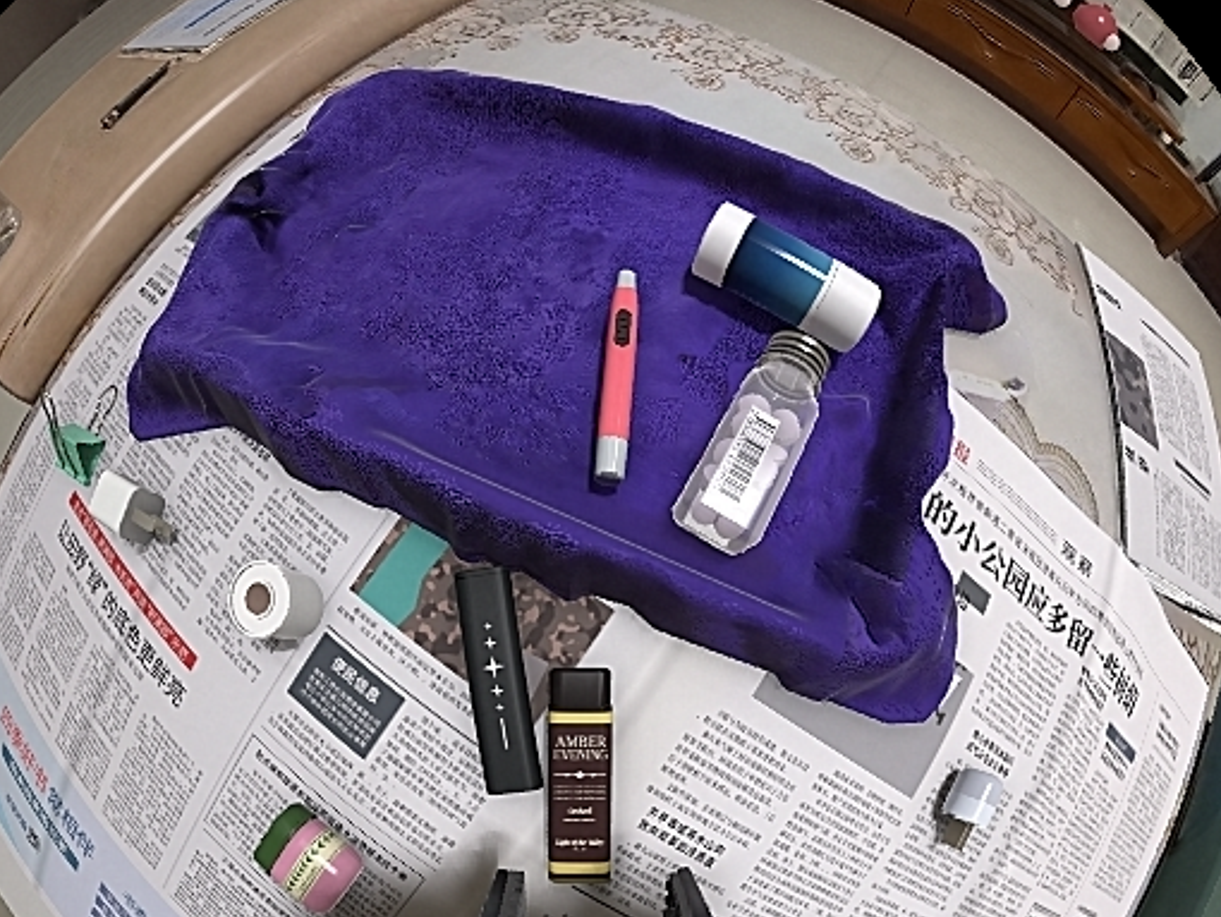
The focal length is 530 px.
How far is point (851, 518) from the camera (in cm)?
19.3
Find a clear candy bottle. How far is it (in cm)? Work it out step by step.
Location: (760, 451)
Endpoints: (716, 430), (792, 472)
Apparent size = √((792 - 716)² + (472 - 430)²) = 87 px
True size ≈ 3.0 cm
Distance from the camera = focal length · true size / apparent size = 530 · 3.0 / 87 = 18.3 cm
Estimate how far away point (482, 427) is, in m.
0.204
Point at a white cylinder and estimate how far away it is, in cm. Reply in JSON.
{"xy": [276, 590], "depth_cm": 16.9}
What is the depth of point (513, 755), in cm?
17.5
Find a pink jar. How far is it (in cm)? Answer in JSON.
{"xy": [307, 863], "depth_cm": 15.3}
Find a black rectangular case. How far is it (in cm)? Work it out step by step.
Location: (511, 709)
Endpoints: (469, 685), (526, 676)
Apparent size = √((526 - 469)² + (685 - 676)²) = 58 px
True size ≈ 2.0 cm
Distance from the camera = focal length · true size / apparent size = 530 · 2.0 / 58 = 18.3 cm
